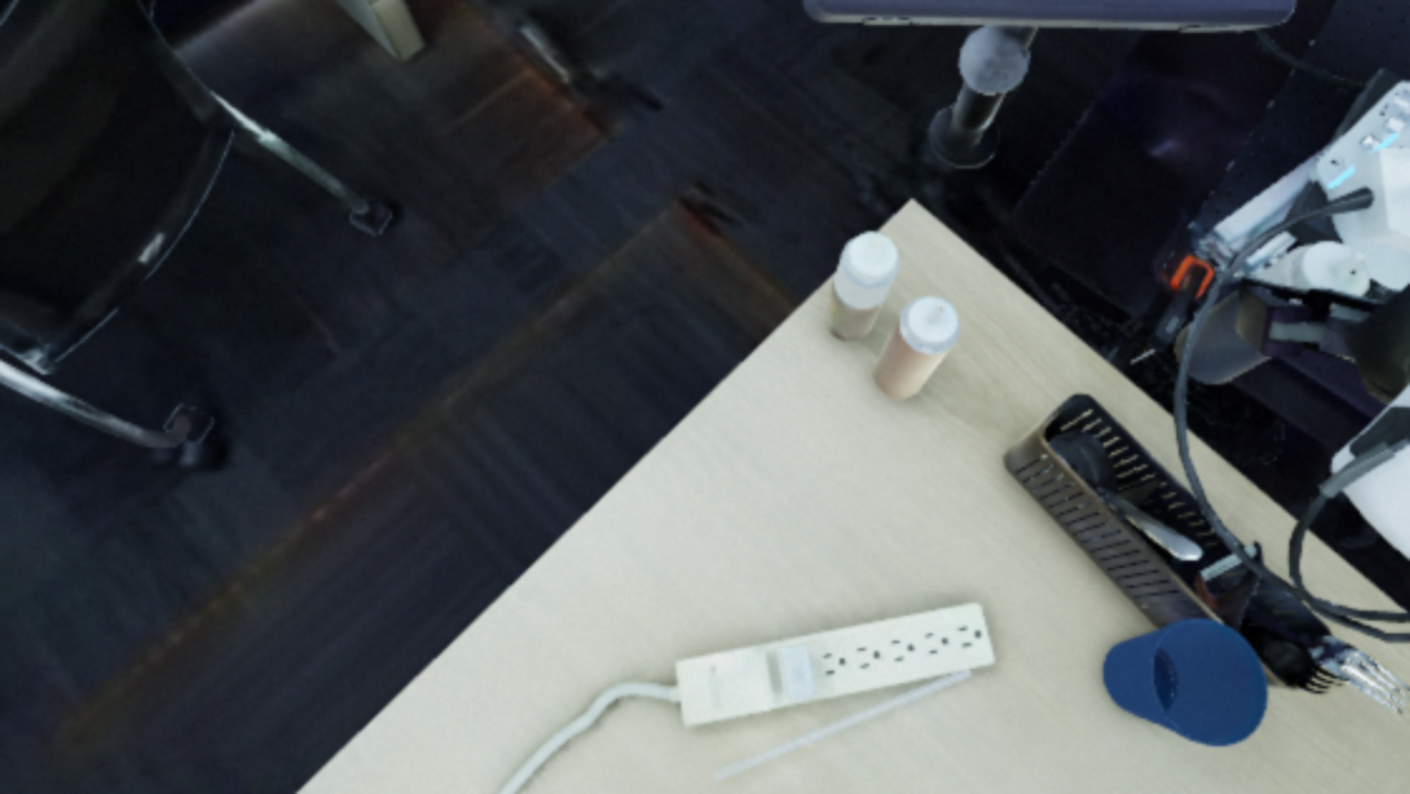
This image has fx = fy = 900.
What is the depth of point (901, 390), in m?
0.814
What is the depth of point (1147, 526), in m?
0.674
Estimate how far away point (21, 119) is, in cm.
89.9
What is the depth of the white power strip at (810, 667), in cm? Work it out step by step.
Real size ≈ 26.2 cm
Edge pixels: (671, 695), (987, 632)
Apparent size = √((987 - 671)² + (695 - 632)²) = 322 px
Depth = focal length × real size / apparent size = 900 × 26.2 / 322 = 73.2 cm
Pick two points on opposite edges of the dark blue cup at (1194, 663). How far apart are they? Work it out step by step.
Real size ≈ 8.6 cm
Edge pixels: (1165, 728), (1214, 620)
Apparent size = √((1214 - 1165)² + (728 - 620)²) = 119 px
